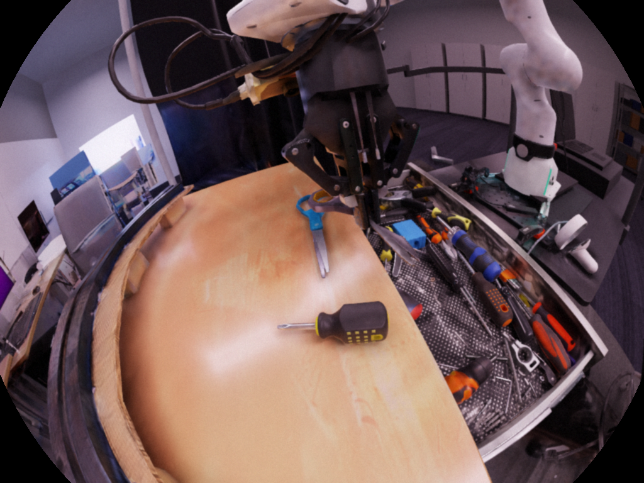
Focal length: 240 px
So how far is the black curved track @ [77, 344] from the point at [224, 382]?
Approximately 16.0cm.

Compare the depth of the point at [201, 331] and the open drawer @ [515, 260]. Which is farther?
The open drawer @ [515, 260].

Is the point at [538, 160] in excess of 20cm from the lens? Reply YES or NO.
YES.

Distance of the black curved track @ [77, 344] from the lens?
Approximately 13.0cm.

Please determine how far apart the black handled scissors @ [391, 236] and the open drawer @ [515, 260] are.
Approximately 28.8cm.

